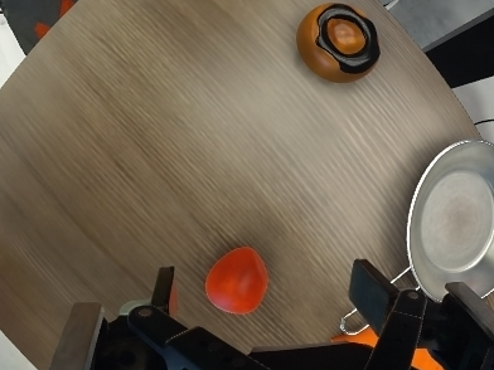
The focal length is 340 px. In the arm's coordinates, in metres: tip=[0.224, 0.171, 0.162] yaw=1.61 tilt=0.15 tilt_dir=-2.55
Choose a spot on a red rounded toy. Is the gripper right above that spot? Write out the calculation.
Red rounded toy: pixel (227, 282)
Where the gripper would land: (253, 237)
Gap right in the image ≈ -0.019 m
Gap up in the image ≈ -0.022 m
Image right, in the arm's axes = (cos(yaw), sin(yaw)) = (cos(1.61), sin(1.61)) = (-0.039, 0.999)
Image up, in the arm's axes = (-sin(yaw), cos(yaw)) = (-0.999, -0.039)
Move = gap right × image right + gap up × image up = -0.019 × (-0.039, 0.999) + (-0.022) × (-0.999, -0.039) = (0.023, -0.018) m
Target = tip + move = (0.224, 0.171) + (0.023, -0.018) = (0.247, 0.153) m
Distance to move = √(0.023² + (-0.018)²) = 0.029 m
Lined up (within 0.02 m)? 0.029 ≥ 0.02, so no
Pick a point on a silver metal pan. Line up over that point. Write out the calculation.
Silver metal pan: pixel (470, 200)
Where the gripper would land: (253, 237)
Gap right in the image ≈ 0.190 m
Gap up in the image ≈ 0.028 m
Image right, in the arm's axes = (cos(yaw), sin(yaw)) = (cos(1.61), sin(1.61)) = (-0.039, 0.999)
Image up, in the arm's axes = (-sin(yaw), cos(yaw)) = (-0.999, -0.039)
Move = gap right × image right + gap up × image up = 0.190 × (-0.039, 0.999) + 0.028 × (-0.999, -0.039) = (-0.035, 0.189) m
Target = tip + move = (0.224, 0.171) + (-0.035, 0.189) = (0.189, 0.360) m
Distance to move = √((-0.035)² + 0.189²) = 0.192 m
Already lined up (within 0.02 m)? 0.192 ≥ 0.02, so no
